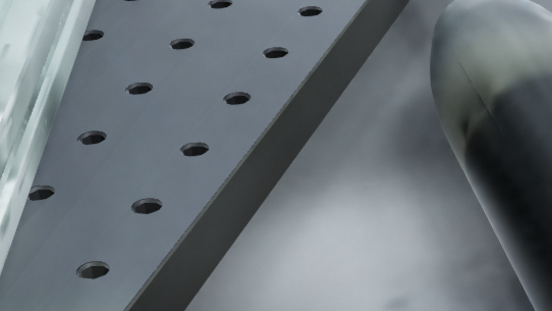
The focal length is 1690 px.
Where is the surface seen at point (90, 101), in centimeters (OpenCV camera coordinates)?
(-4.4, -1.3, 40.8)

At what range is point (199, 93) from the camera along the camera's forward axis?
407 millimetres

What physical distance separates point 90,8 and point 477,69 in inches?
4.95

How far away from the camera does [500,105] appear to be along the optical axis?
1.144ft

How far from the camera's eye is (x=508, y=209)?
32.9cm

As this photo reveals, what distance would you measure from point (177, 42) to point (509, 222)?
13.5cm

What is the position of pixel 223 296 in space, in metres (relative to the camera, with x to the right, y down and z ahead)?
(-0.011, 0.030, 0.359)

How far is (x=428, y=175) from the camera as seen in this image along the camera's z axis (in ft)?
1.297

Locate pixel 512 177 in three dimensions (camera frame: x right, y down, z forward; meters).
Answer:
(0.046, 0.004, 0.331)

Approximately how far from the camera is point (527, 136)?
334mm

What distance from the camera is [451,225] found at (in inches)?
14.77

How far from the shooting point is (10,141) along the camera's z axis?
35.4cm

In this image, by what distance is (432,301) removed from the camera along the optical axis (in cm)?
35.0

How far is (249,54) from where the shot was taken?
1.391ft
